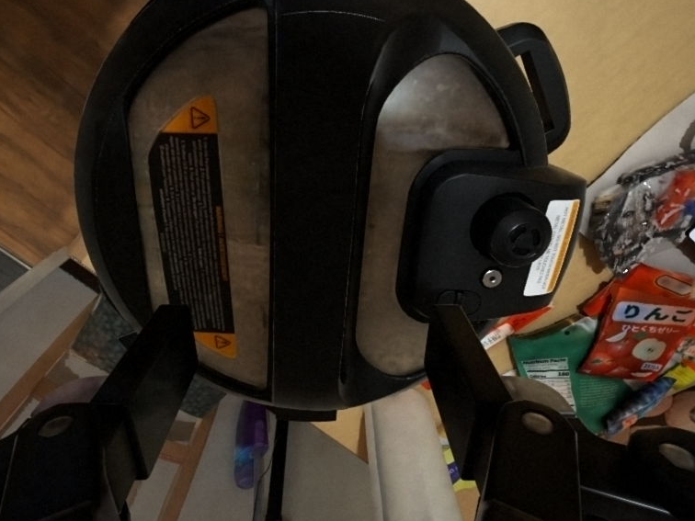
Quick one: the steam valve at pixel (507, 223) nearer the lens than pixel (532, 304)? yes
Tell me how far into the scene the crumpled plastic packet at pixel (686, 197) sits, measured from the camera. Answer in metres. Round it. 0.47 m
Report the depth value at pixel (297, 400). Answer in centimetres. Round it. 20 cm
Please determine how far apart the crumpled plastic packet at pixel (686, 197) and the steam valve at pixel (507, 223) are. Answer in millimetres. 422 mm
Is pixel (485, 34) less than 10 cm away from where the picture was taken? no
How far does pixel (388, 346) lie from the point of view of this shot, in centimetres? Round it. 24 cm
